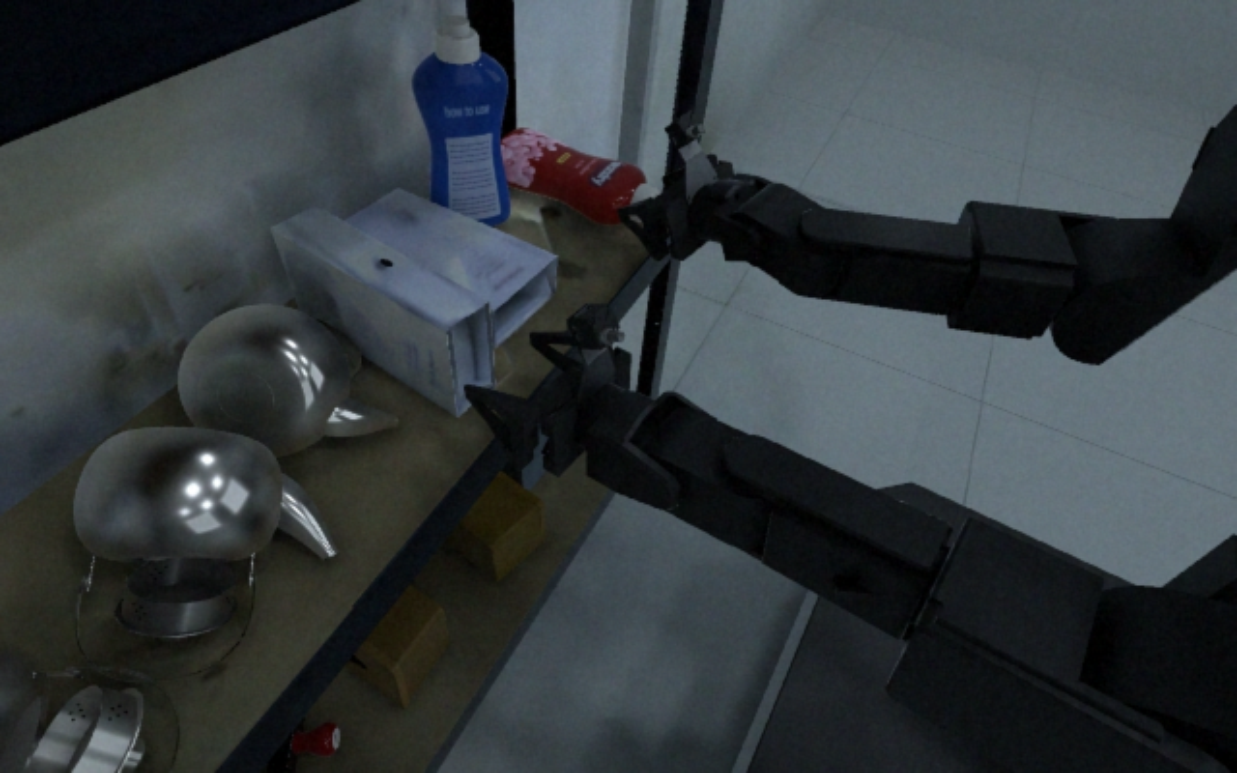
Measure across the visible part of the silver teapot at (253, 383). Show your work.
Physical span ≈ 17.1 cm
Edge pixels: (181, 403), (361, 355)
Span in the image = √((361 - 181)² + (403 - 355)²) = 186 px
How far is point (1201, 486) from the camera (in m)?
1.421
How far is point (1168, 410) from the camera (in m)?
1.564
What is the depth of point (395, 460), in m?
0.615
